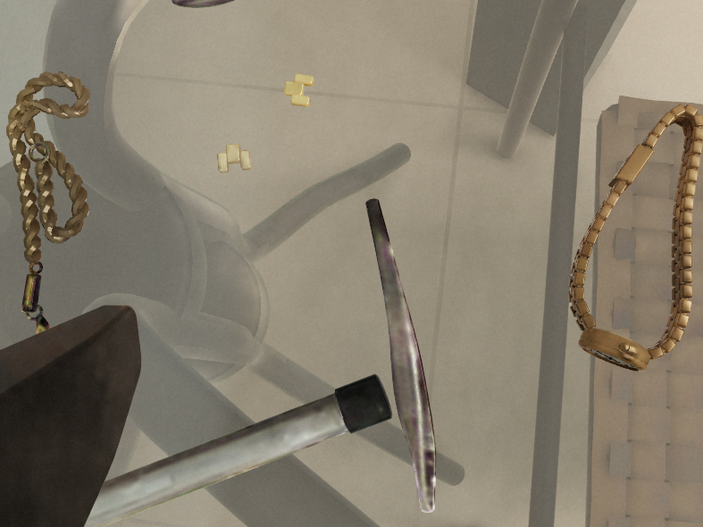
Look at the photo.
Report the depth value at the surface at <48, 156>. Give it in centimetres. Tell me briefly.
Seen from the camera, the surface at <48, 156> lies at a depth of 26.6 centimetres.
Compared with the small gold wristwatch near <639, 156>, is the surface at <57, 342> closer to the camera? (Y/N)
Y
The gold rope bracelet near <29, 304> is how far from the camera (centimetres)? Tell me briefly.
From the viewpoint of this photo, the gold rope bracelet near <29, 304> is 26.0 centimetres away.
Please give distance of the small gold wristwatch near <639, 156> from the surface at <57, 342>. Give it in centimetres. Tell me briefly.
The small gold wristwatch near <639, 156> and the surface at <57, 342> are 19.3 centimetres apart.
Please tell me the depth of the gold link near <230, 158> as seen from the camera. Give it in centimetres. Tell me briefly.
From the viewpoint of this photo, the gold link near <230, 158> is 26.2 centimetres away.
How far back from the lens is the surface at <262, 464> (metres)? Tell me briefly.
The camera is separated from the surface at <262, 464> by 0.241 metres.
